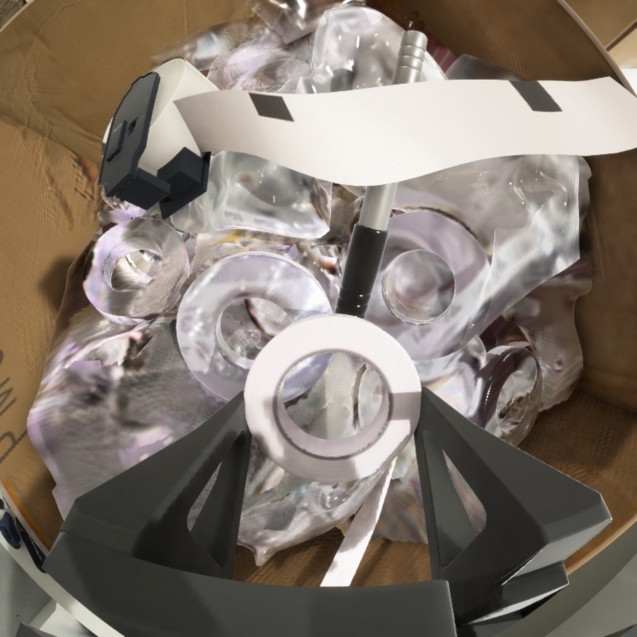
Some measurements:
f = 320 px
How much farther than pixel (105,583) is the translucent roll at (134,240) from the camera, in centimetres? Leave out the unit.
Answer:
12.8
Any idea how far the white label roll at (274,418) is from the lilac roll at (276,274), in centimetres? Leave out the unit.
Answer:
5.5
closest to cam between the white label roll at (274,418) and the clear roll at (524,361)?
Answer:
white label roll
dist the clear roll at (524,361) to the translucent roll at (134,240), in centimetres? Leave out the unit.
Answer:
23.2
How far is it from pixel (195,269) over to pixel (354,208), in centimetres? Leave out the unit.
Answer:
8.5
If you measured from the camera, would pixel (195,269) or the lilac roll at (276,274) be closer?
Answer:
lilac roll at (276,274)
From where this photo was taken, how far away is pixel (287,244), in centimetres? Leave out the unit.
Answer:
15.6
